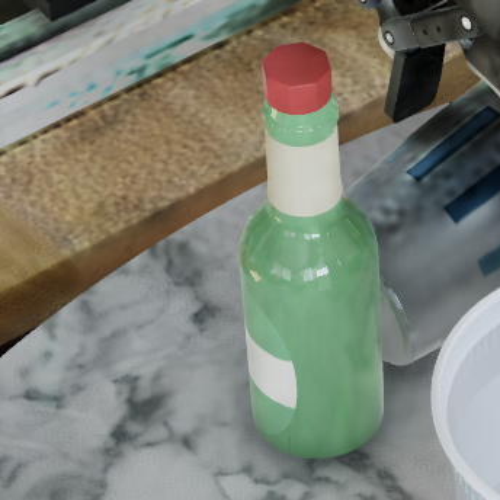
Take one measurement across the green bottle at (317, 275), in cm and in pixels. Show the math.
Physical size ≈ 4.8 cm
Endpoints: (241, 281), (379, 271)
Size in pixels = √((379 - 241)² + (281 - 271)²) = 138 px
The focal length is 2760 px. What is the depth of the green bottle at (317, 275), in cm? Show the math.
Depth = focal length × physical size / size in pixels = 2760 × 4.8 / 138 = 96.0 cm
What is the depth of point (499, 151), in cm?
102.4
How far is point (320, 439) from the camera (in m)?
1.01
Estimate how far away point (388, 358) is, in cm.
104.5
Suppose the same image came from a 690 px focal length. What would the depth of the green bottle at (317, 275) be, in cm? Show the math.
Depth = focal length × physical size / size in pixels = 690 × 4.8 / 138 = 24.0 cm
